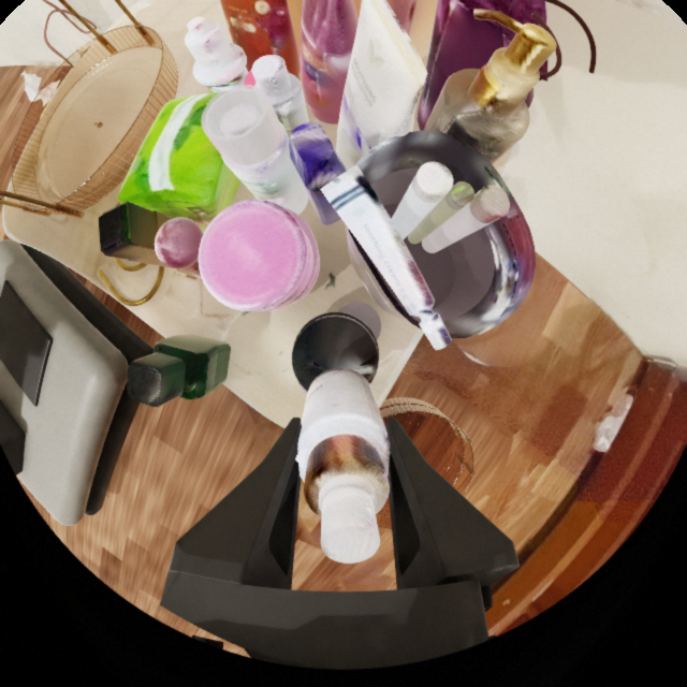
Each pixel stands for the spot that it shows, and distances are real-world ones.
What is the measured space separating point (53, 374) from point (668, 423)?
1.167 m

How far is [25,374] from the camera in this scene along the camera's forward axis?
37.5 cm

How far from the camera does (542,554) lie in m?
0.526

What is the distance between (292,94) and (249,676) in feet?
0.742

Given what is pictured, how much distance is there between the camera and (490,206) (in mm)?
140

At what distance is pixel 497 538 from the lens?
0.199 ft

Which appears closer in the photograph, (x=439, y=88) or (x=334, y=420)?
(x=334, y=420)

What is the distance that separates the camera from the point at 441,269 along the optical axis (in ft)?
0.888

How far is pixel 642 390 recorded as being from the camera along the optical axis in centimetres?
51.0

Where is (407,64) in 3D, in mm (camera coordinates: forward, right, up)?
(93, 25, 111)

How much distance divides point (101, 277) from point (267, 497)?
0.325m

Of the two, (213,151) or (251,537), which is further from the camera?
(213,151)

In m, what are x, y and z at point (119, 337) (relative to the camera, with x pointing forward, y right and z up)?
(0.467, -0.387, 0.010)

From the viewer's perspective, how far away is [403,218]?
0.629ft

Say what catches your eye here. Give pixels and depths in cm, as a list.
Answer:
- white bottle (347,408): 12.6 cm

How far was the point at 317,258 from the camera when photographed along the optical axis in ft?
0.690

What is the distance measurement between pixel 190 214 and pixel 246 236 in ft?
0.279

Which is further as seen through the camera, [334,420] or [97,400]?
[97,400]
